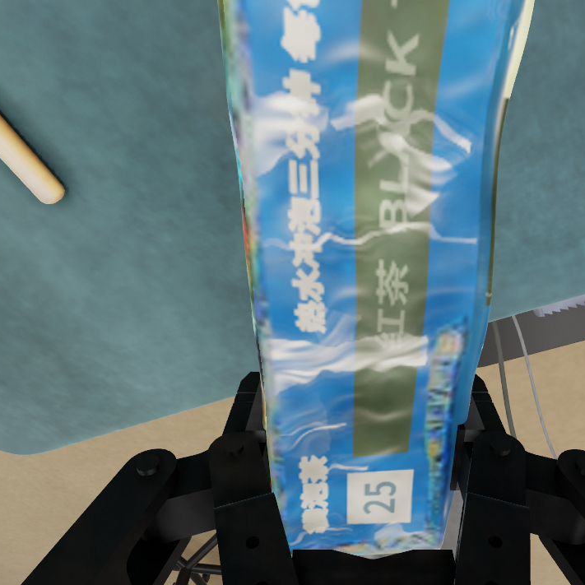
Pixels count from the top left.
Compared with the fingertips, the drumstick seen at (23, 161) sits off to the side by 186mm to the left.
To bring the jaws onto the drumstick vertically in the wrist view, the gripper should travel 42mm up.
